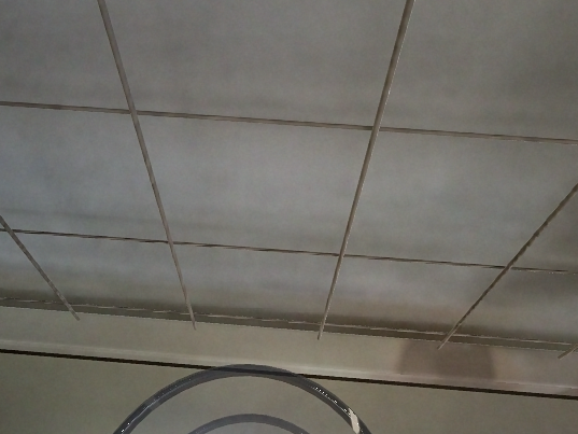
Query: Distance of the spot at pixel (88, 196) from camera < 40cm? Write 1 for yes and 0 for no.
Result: 1
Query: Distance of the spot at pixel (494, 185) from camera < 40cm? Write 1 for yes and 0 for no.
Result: 1
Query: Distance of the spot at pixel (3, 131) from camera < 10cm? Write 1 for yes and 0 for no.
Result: 0
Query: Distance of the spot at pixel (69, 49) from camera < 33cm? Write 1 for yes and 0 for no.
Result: 1
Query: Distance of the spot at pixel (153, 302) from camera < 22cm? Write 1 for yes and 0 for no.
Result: 0
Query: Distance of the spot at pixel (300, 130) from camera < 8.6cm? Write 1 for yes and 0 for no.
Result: 0
